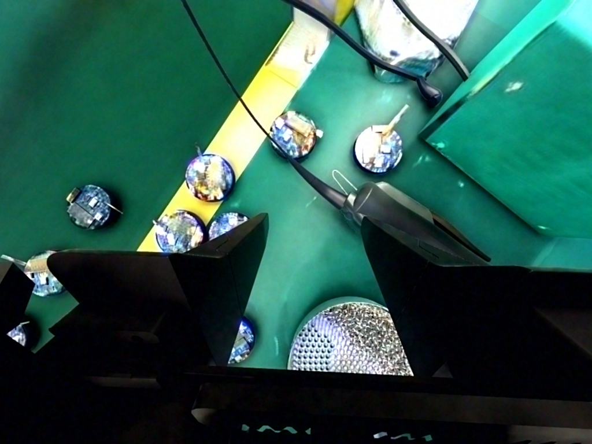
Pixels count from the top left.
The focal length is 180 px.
the black cable at pixel [461, 66] side relative to gripper (left/right) = Right
fingertip distance (the spot at pixel [346, 137]) = 11 centimetres
jaw alignment to the round electronic disc at pixel [387, 149] = 7 centimetres to the right / 3 centimetres up
TCP proximity winner the dark tool cord at pixel [317, 184] vs the spot at pixel [169, 198] = The dark tool cord at pixel [317, 184]
